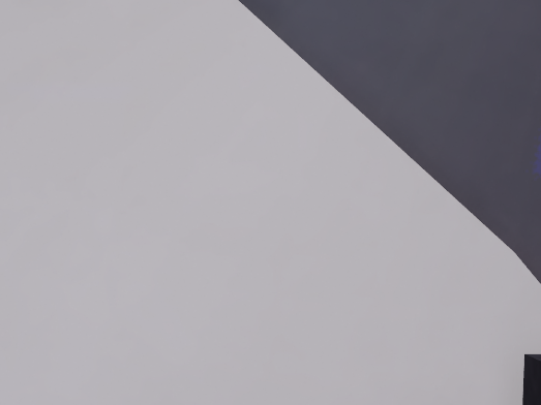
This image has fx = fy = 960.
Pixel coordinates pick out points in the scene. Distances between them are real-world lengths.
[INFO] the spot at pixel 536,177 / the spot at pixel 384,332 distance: 3.5 centimetres
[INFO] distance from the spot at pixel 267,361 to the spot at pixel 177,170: 2.8 centimetres
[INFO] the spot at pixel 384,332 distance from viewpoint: 11.1 centimetres
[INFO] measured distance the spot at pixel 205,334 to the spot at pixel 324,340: 1.3 centimetres
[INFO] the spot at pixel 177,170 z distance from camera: 12.1 centimetres
